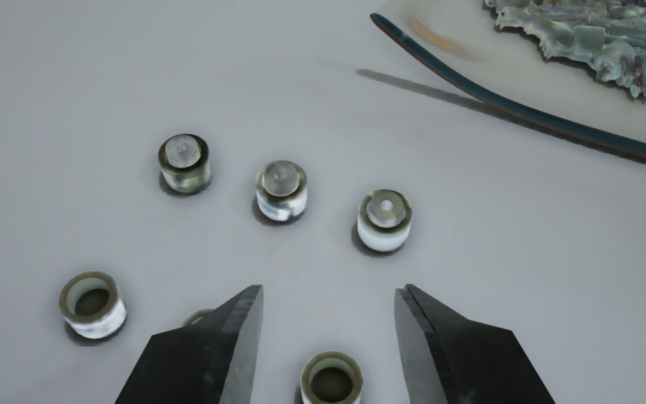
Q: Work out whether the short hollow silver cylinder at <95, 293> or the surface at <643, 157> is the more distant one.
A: the surface at <643, 157>
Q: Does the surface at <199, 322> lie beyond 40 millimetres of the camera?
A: yes
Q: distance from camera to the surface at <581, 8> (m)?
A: roughly 0.229 metres
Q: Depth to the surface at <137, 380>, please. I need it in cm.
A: roughly 8.0 centimetres
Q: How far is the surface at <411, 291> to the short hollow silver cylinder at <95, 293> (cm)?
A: roughly 9.4 centimetres
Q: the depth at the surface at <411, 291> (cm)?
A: roughly 11.7 centimetres
